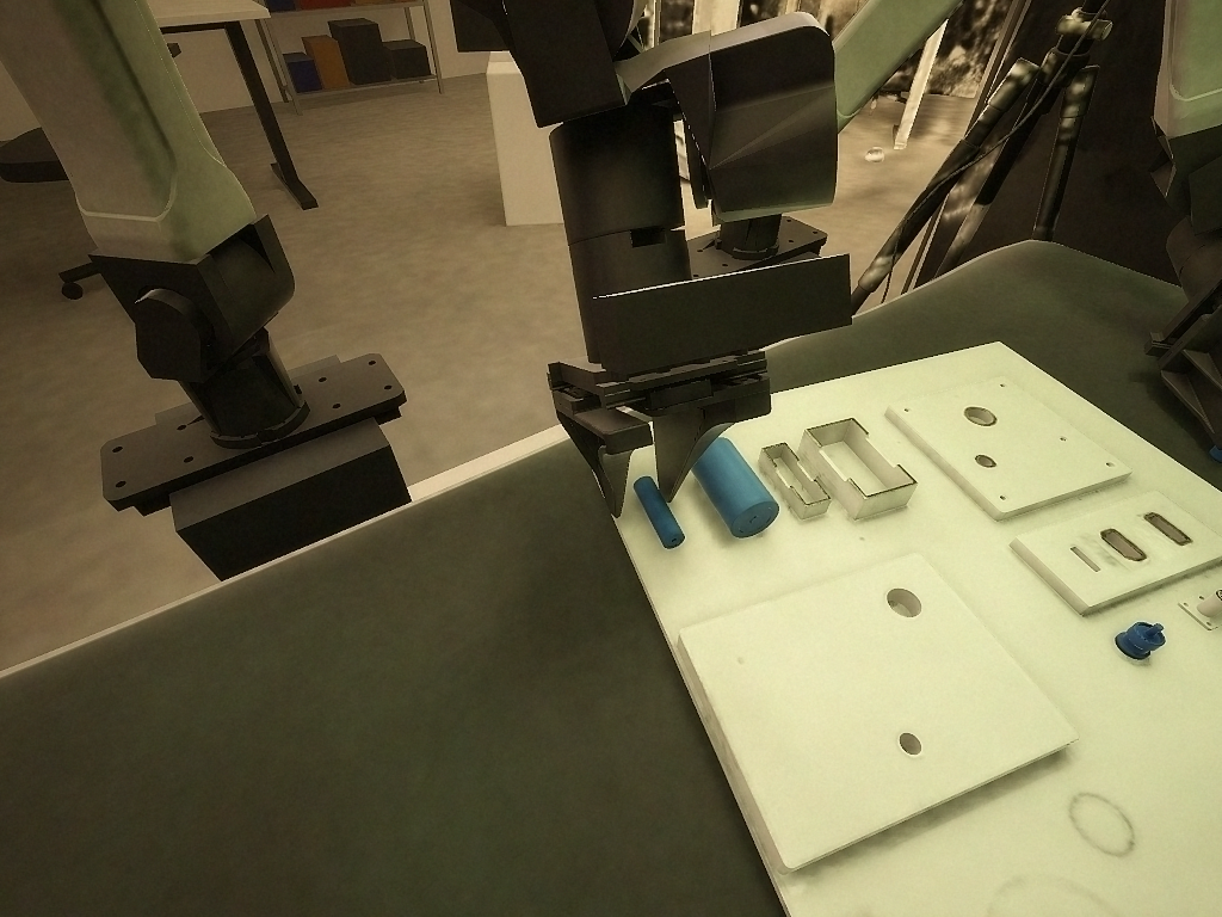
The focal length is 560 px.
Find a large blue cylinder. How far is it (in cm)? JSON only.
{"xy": [720, 461], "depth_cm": 34.4}
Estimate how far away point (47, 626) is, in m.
1.118
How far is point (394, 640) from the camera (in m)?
0.302
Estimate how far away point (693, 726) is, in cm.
27.1
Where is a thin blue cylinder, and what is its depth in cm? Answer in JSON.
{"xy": [647, 497], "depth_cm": 34.8}
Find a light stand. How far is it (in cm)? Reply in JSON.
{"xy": [1081, 34], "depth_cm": 58.5}
